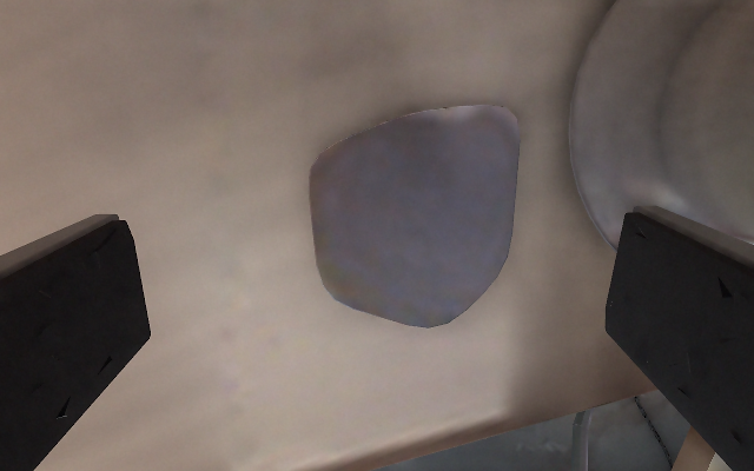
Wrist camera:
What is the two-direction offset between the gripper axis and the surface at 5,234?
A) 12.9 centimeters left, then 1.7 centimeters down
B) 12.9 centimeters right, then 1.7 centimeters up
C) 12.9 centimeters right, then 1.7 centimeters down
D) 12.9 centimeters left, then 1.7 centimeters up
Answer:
A)
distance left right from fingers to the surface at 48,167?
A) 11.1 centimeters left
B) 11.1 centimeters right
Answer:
A)
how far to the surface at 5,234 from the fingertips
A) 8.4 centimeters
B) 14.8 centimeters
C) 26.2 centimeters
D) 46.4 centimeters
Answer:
B)
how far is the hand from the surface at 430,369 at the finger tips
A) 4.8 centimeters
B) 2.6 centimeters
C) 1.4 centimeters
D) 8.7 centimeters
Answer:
D)
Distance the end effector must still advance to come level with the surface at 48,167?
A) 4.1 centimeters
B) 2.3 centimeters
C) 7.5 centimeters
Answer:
C)
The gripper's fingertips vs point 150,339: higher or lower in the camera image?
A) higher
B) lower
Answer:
A)
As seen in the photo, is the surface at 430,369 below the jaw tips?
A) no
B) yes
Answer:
B)
